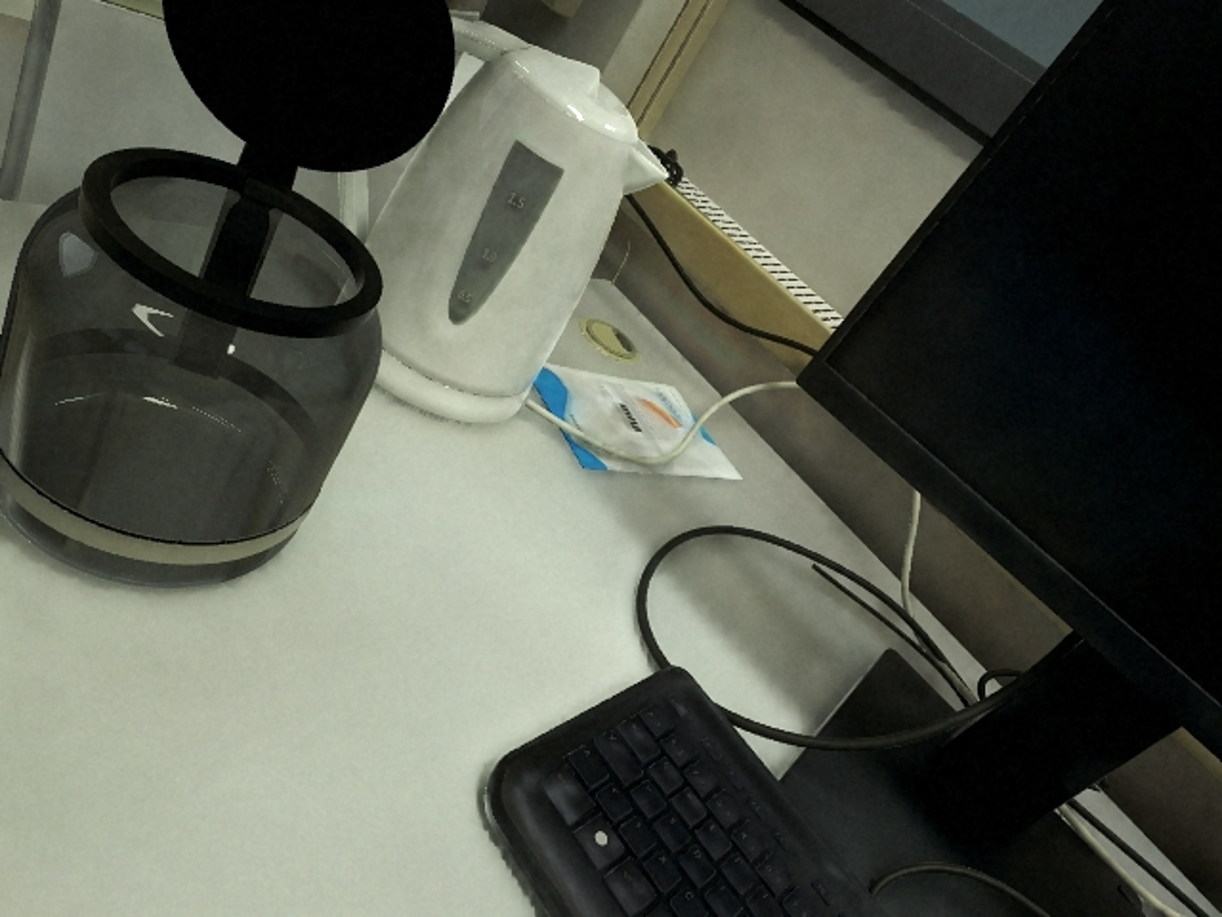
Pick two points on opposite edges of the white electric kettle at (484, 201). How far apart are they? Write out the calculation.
Real size ~ 22.4 cm
Edge pixels: (388, 351), (576, 61)
Apparent size = sqrt((576 - 388)**2 + (351 - 61)**2) = 346 px
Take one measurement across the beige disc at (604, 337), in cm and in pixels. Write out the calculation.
Real size ~ 7.3 cm
Edge pixels: (580, 321), (639, 360)
Apparent size = sqrt((639 - 580)**2 + (360 - 321)**2) = 71 px
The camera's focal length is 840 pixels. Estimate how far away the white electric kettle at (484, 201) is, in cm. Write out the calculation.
Distance = focal length * real size / apparent size = 840 * 22.4 / 346 = 54.4 cm
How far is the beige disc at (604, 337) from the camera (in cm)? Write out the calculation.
Distance = focal length * real size / apparent size = 840 * 7.3 / 71 = 86.4 cm
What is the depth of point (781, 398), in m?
0.918
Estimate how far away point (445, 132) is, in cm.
53.2
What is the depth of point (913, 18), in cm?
78.6
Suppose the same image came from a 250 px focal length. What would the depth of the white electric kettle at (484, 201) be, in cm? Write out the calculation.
Distance = focal length * real size / apparent size = 250 * 22.4 / 346 = 16.2 cm
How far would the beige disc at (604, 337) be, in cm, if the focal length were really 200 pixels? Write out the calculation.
Distance = focal length * real size / apparent size = 200 * 7.3 / 71 = 20.6 cm
